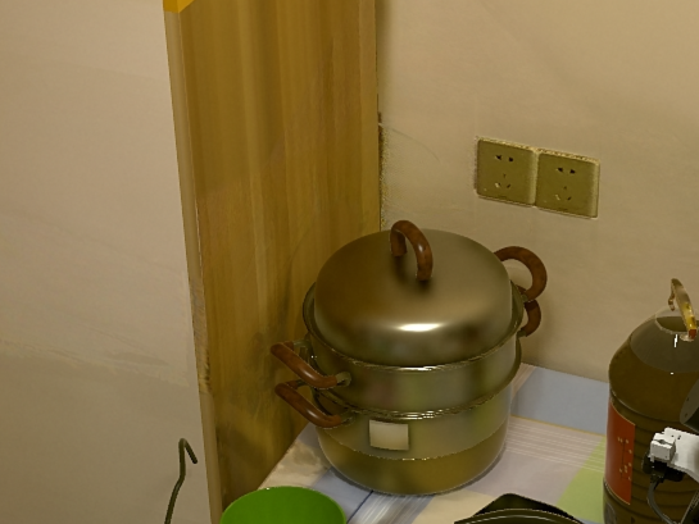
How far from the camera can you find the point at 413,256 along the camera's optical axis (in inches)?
97.59

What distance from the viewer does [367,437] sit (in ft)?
8.085

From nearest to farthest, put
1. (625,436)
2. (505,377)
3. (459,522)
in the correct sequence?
(459,522), (625,436), (505,377)

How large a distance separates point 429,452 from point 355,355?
16.2cm

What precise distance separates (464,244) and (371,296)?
0.556 ft

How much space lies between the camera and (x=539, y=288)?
254.8cm

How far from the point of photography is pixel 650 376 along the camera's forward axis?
2276mm

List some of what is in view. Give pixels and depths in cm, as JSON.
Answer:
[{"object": "steel steamer tier", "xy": [352, 387], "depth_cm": 243.7}, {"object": "steel steamer pot", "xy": [425, 438], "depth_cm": 245.0}]

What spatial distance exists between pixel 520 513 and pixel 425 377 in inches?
11.58

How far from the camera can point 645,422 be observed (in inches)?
90.26

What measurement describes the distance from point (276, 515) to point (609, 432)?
1.363 ft

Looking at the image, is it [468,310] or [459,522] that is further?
[468,310]

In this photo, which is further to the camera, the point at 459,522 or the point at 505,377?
the point at 505,377

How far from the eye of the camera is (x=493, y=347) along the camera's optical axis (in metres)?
2.429

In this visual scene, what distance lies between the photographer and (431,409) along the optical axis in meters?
2.424

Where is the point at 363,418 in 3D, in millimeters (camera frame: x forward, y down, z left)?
(2450, 195, -18)

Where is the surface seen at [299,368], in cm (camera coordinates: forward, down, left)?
(238.9, 12.9, 6.1)

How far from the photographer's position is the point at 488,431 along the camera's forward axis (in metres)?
2.494
